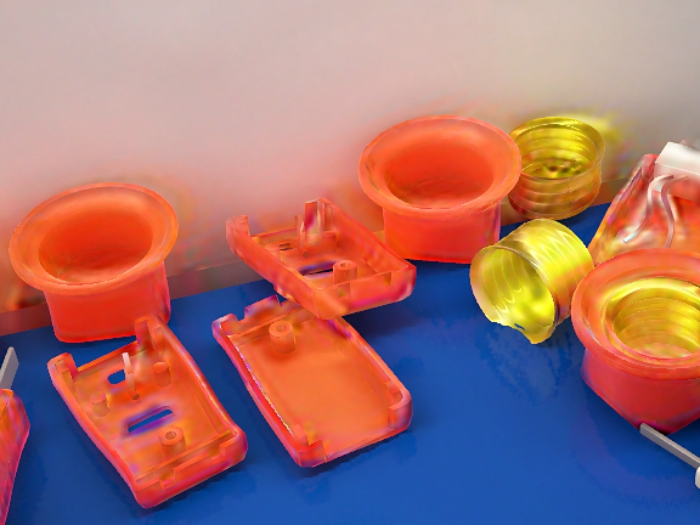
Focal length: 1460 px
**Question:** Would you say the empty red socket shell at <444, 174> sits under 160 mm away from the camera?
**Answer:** no

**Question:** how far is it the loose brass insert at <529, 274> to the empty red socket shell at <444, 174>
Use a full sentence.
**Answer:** As the crow flies, the loose brass insert at <529, 274> to the empty red socket shell at <444, 174> is 42 mm.

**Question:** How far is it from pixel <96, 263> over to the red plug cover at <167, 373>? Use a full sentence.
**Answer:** Between pixel <96, 263> and the red plug cover at <167, 373>, the distance is 47 mm.

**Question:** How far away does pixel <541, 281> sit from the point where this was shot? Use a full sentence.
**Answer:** Pixel <541, 281> lies at roughly 381 mm from the camera.

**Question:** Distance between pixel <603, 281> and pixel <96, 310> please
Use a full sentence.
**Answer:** Going straight from pixel <603, 281> to pixel <96, 310> covers 128 mm.

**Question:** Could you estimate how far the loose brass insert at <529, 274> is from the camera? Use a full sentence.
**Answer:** Relative to the camera, the loose brass insert at <529, 274> sits at a depth of 383 mm.

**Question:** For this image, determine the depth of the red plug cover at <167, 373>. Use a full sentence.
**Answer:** The distance between the lens and the red plug cover at <167, 373> is 364 mm.

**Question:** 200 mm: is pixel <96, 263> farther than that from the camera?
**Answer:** yes

